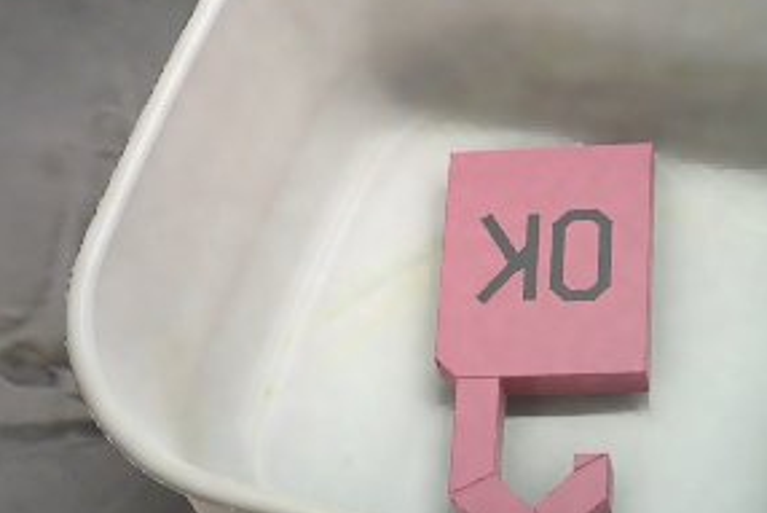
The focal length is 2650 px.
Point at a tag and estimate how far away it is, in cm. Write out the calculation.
Location: (577, 261)
Endpoints: (434, 348), (651, 353)
Apparent span = √((651 - 434)² + (353 - 348)²) = 217 px
True span ≈ 4.5 cm
Distance = focal length × true span / apparent span = 2650 × 4.5 / 217 = 55.0 cm
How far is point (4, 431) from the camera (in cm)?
57.3
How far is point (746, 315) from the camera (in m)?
0.552
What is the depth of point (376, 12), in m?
0.585
